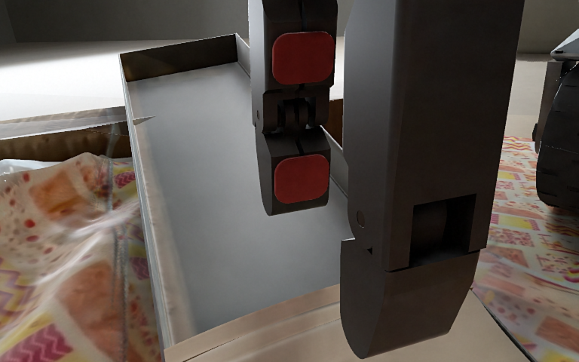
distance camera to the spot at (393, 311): 16 centimetres
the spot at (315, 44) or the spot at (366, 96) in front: the spot at (366, 96)
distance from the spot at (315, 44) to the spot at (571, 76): 28 centimetres
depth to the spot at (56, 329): 31 centimetres
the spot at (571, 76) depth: 39 centimetres
